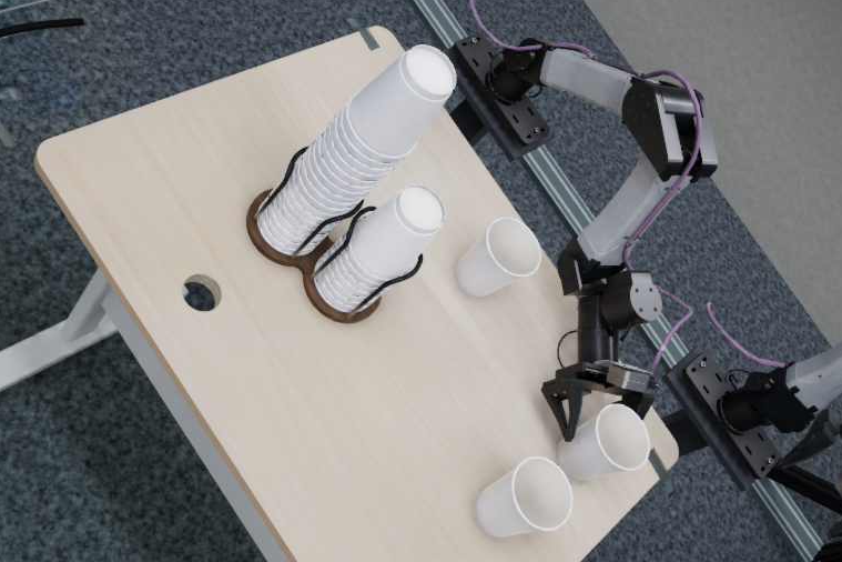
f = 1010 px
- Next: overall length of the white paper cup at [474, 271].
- 13 centimeters.
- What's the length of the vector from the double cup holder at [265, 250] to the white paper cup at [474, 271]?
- 29 centimeters.
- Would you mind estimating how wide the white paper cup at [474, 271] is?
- 8 centimeters.
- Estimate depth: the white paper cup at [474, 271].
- 137 centimeters.
